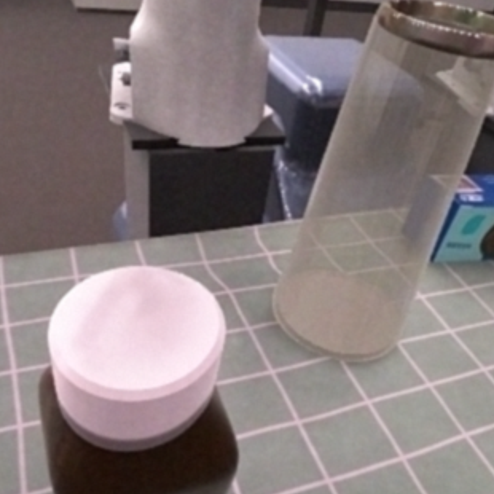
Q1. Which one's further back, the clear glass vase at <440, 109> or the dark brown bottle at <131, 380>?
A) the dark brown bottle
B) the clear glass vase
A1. B) the clear glass vase

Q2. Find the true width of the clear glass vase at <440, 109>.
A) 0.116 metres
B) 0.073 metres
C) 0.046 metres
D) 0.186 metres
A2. B) 0.073 metres

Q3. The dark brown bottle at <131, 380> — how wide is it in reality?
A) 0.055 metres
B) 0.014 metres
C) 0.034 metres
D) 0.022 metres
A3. C) 0.034 metres

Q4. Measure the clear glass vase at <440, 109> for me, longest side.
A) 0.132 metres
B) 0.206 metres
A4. B) 0.206 metres

